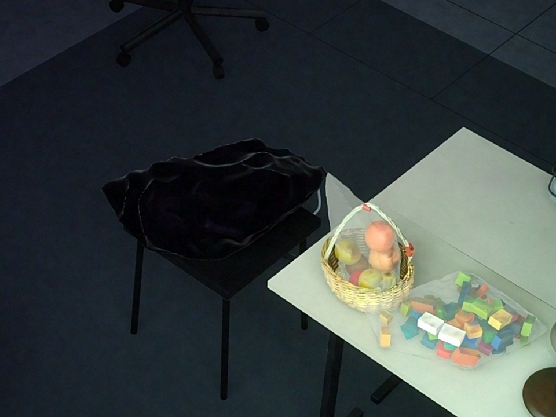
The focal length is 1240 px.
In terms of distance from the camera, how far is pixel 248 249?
3.395 metres

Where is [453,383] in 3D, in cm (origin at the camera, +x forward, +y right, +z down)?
(269.0, 38.2, 38.1)

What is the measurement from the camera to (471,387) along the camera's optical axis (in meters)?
2.686

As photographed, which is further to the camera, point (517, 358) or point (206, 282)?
point (206, 282)

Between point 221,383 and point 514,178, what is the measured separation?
3.383 ft

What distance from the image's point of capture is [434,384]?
268.7 cm

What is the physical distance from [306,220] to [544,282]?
0.799m

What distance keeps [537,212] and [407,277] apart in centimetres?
51.0

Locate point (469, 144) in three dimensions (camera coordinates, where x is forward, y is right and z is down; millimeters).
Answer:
(3286, 508, -170)

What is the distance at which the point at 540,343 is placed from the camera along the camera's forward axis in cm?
278.7

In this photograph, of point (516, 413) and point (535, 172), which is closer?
point (516, 413)

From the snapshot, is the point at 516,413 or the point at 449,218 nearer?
the point at 516,413

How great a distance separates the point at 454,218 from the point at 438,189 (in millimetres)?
107

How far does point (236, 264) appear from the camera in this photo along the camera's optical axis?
335.1cm

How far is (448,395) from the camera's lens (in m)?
2.666

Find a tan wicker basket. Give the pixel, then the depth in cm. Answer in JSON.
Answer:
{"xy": [337, 285], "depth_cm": 278.1}

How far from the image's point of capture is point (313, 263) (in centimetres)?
293.5

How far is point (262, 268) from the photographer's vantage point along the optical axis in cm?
335.7
